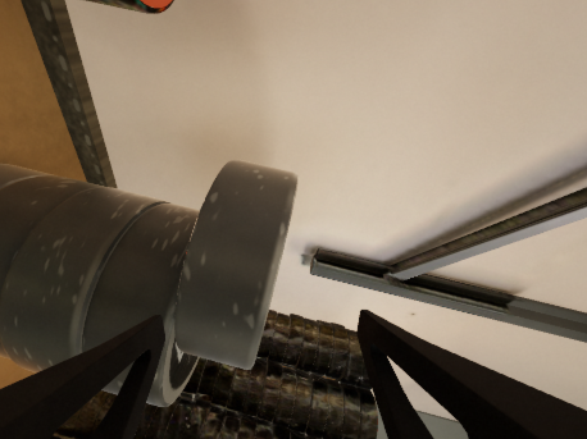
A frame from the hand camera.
Projected onto the approach axis, the distance from the fingertips to the grey duct tape roll located at (224, 255) comes to 25 millimeters.
Relative to the jaws, the side-to-side position of the grey duct tape roll located at (224, 255) is 19 millimeters left.
From the end effector fingertips to point (332, 385) it is 273 millimeters.
Depth-wise, along the approach, point (159, 383) lies in front of the fingers by 13 millimeters.
Lining my fingers up with point (159, 383) takes a sideways move of 59 millimeters left.
For the arm to point straight at the grey duct tape roll located at (224, 255), its up/down shift in the gripper's own frame is 22 millimeters up.
